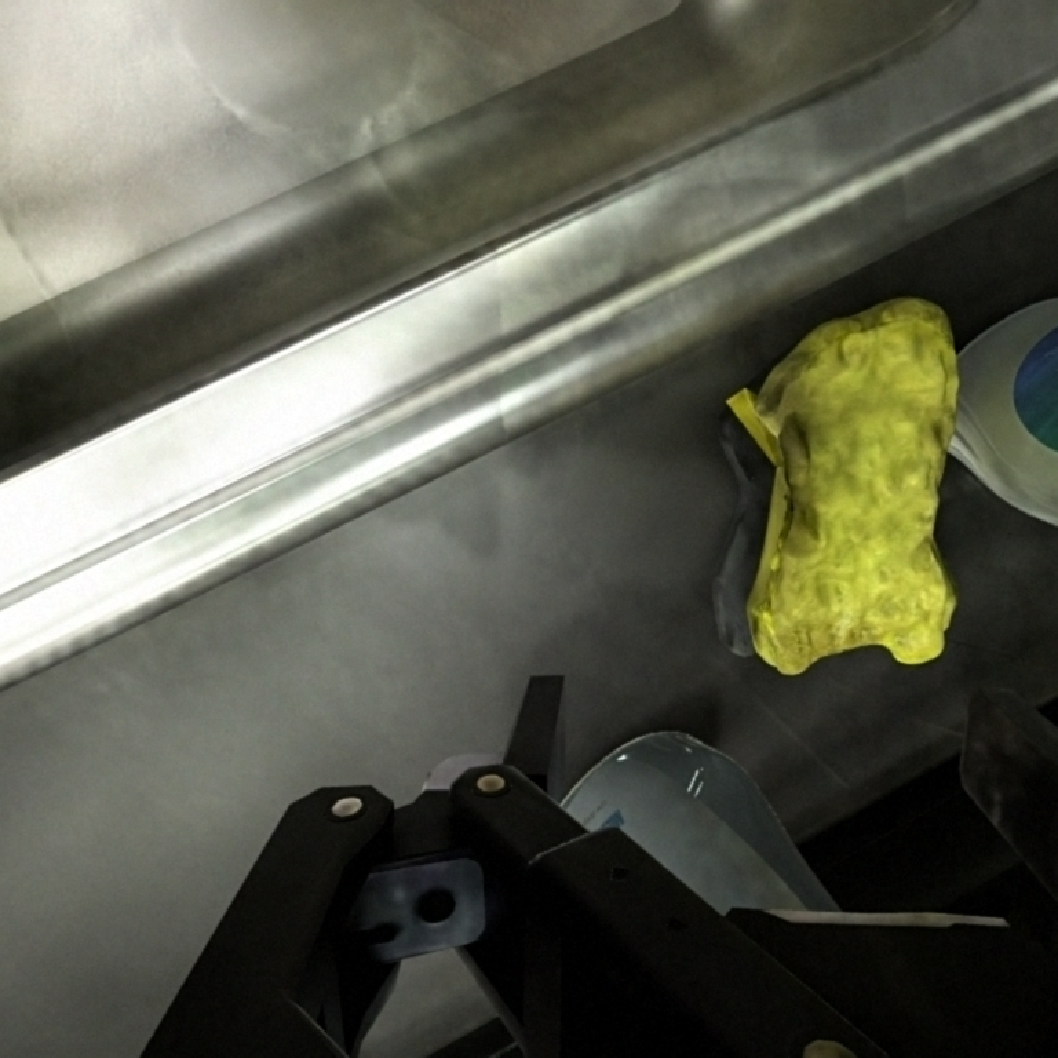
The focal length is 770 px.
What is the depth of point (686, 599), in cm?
23.1
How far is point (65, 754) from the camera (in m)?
0.199
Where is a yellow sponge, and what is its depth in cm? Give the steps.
Position in the image: (792, 551)
Endpoints: (835, 318), (835, 652)
Apparent size = 652 − 318 = 334 px
True size ≈ 9.4 cm
Depth = focal length × true size ÷ apparent size = 770 × 9.4 ÷ 334 = 21.7 cm
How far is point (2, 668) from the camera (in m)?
0.181
